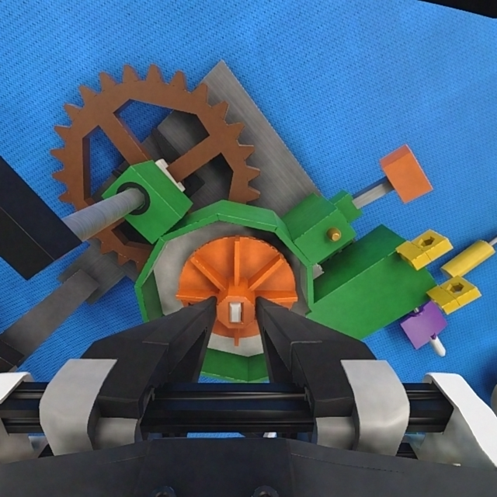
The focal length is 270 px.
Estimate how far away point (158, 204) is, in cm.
14.4
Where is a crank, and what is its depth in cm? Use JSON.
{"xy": [39, 249], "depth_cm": 7.3}
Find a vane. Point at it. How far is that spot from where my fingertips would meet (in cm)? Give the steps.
Where the fingertips would meet: pixel (236, 300), depth ≈ 16.3 cm
Vane: pixel (416, 331), depth ≈ 23.9 cm
Forward = object depth − fingertip depth = 23.9 − 16.3 = 7.6 cm
Right of the fingertips ≈ 15.7 cm
Down from the fingertips ≈ 4.2 cm
Straight-line distance = √(forward² + right² + down²) = √(7.6² + 15.7² + 4.2²) = 17.9 cm
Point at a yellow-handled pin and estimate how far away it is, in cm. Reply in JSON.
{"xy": [482, 249], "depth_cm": 21.1}
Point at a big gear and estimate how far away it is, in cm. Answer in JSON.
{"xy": [95, 109], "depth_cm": 16.2}
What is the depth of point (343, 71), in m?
0.176
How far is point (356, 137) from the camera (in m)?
0.192
